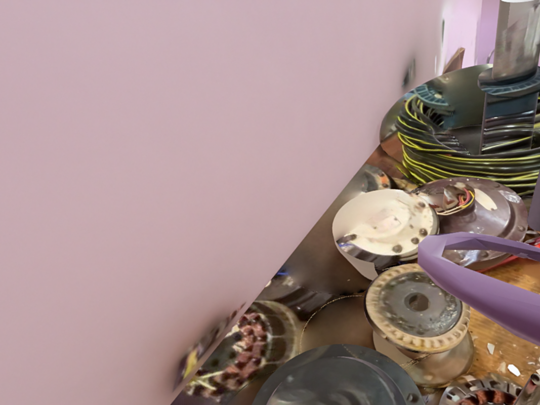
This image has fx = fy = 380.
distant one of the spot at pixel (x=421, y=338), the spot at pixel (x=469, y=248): the spot at pixel (x=421, y=338)
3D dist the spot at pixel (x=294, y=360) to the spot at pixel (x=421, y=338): 16.2 centimetres
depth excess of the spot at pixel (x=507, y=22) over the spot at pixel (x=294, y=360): 8.3 centimetres
